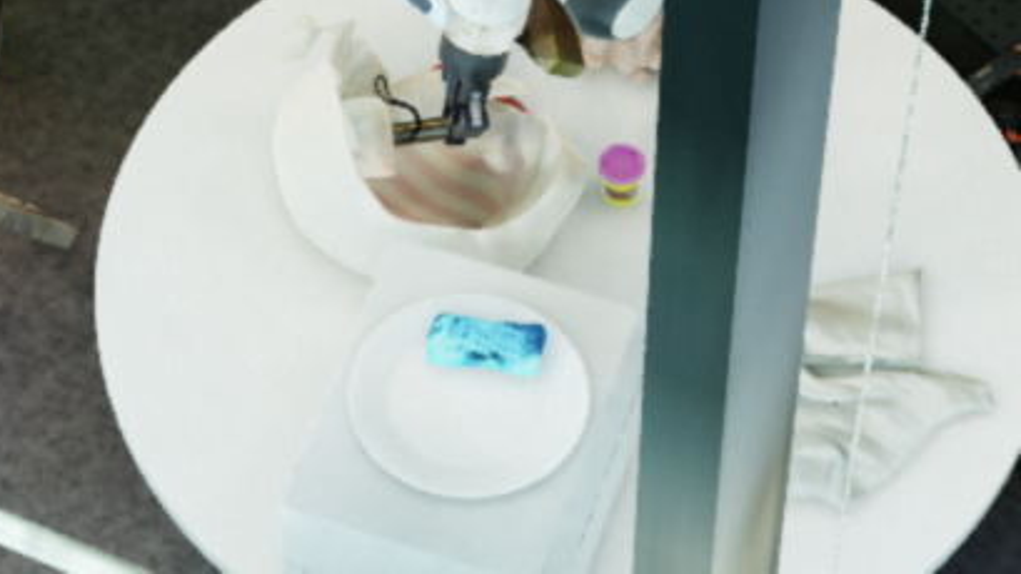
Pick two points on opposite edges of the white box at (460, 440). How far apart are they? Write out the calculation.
True size ≈ 31.8 cm
Edges: (325, 400), (618, 487)
Size in pixels = √((618 - 325)² + (487 - 400)²) = 306 px
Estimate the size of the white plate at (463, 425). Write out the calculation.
True size ≈ 23.7 cm
Edges: (346, 396), (589, 396)
Size in pixels = 589 - 346 = 243 px
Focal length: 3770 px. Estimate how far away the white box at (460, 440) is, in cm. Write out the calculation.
Depth = focal length · true size / size in pixels = 3770 · 31.8 / 306 = 391.8 cm
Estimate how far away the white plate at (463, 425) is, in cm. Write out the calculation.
Depth = focal length · true size / size in pixels = 3770 · 23.7 / 243 = 367.7 cm
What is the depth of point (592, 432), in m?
3.668
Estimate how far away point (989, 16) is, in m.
4.209
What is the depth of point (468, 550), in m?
3.591
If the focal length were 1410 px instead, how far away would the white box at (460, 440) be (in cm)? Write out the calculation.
Depth = focal length · true size / size in pixels = 1410 · 31.8 / 306 = 146.5 cm
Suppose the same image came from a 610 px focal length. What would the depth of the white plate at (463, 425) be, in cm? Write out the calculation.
Depth = focal length · true size / size in pixels = 610 · 23.7 / 243 = 59.5 cm
